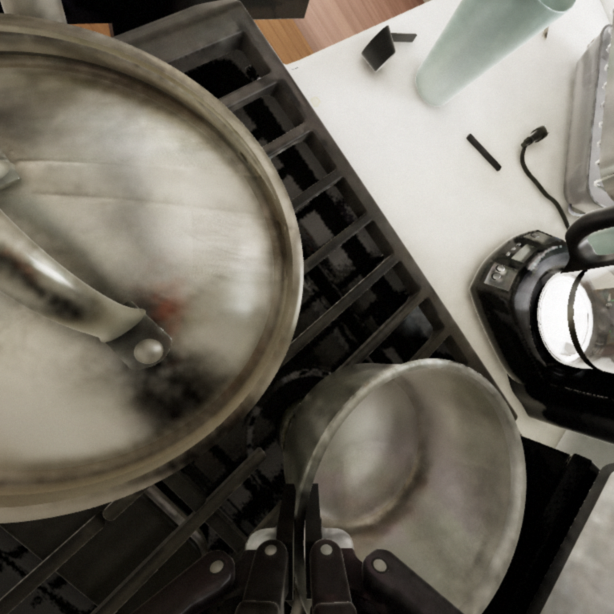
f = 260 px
Would you say pixel [353, 150] lies more than 66 centimetres from where the camera is? Reply YES or NO.
=> NO
Would you say the pot lid at [108, 163] lies more than 20 centimetres from where the camera is? Reply YES or NO.
=> NO
Would you say the stove grate at [187, 33] lies more than 16 centimetres from where the camera is? Reply YES or NO.
=> YES
Would you say pixel [477, 542] lies more than 30 centimetres from where the camera is? Reply YES or NO.
=> NO
Would you say the black utensil at [379, 42] lies more than 70 centimetres from where the camera is? Reply YES or NO.
=> NO
Would you say the teal cup at [467, 36] lies more than 55 centimetres from where the camera is? Reply YES or NO.
=> NO
